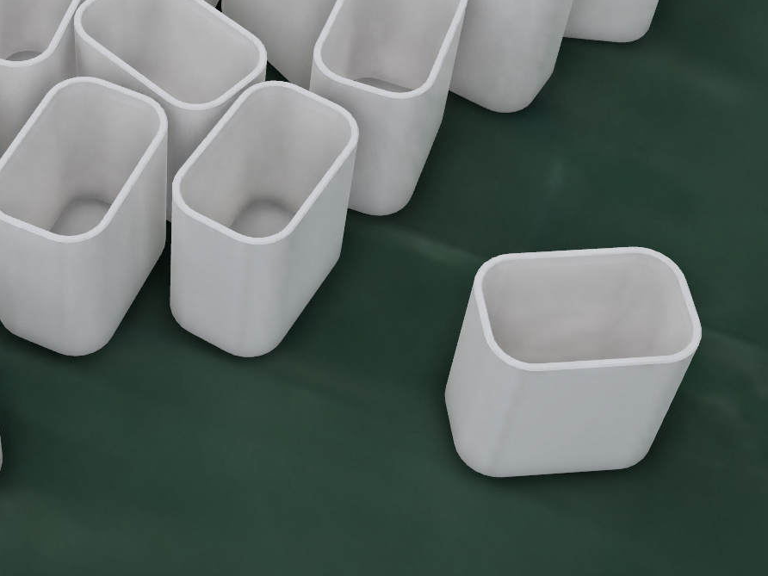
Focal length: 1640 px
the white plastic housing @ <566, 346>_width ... 5.0cm
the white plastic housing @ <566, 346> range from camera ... 35.1cm
